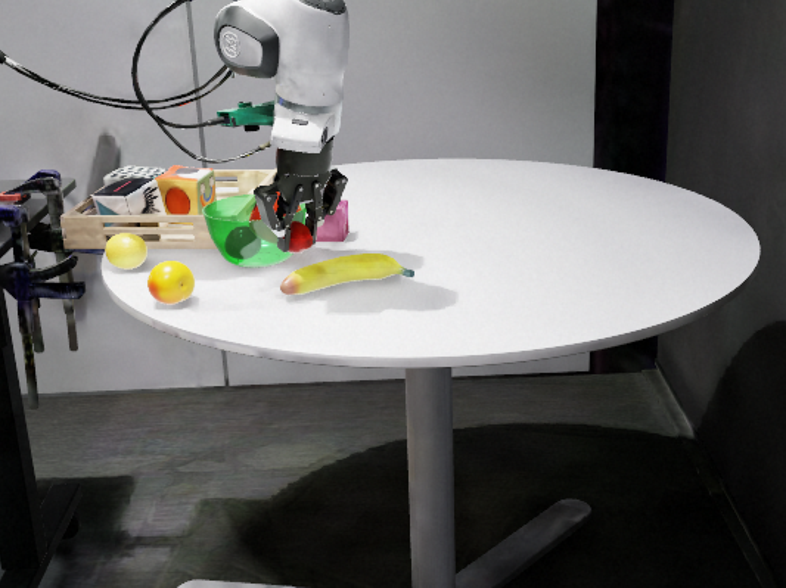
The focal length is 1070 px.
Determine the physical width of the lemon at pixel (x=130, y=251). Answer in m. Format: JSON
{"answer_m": 0.06}
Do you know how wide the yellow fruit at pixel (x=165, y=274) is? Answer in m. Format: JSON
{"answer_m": 0.06}
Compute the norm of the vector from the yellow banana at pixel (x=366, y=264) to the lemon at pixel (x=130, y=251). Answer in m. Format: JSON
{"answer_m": 0.35}
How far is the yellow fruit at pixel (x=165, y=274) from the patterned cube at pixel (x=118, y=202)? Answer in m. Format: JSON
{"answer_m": 0.31}
